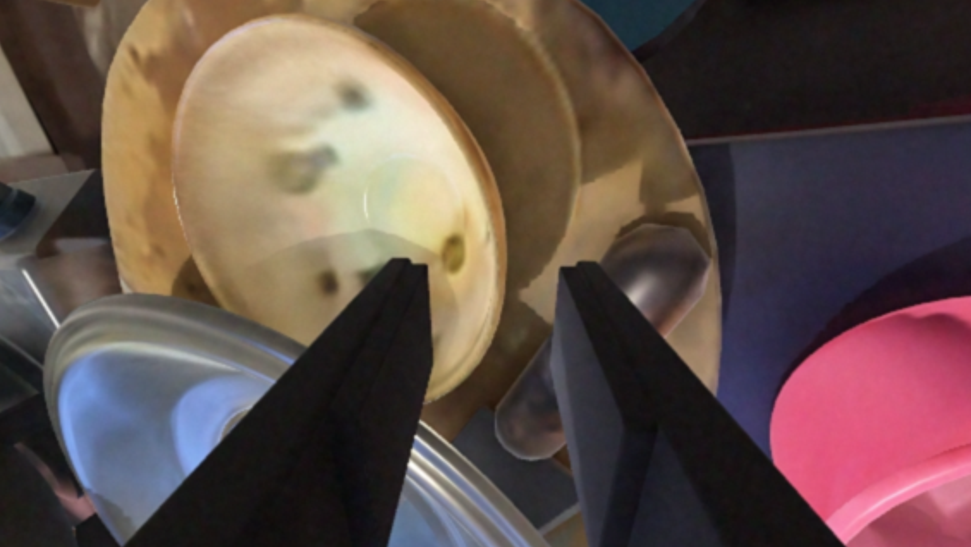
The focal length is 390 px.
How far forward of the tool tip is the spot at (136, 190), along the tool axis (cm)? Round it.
Roughly 16 centimeters.
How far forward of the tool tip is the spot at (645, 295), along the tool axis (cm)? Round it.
Roughly 4 centimeters.
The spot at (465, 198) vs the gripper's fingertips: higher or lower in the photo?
In the photo, the spot at (465, 198) appears higher than the gripper's fingertips.
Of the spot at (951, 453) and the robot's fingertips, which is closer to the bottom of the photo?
The spot at (951, 453) is closer to the bottom edge than the robot's fingertips.
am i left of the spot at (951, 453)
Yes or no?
yes
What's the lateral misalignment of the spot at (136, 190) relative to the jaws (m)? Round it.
Close to 0.20 meters left.
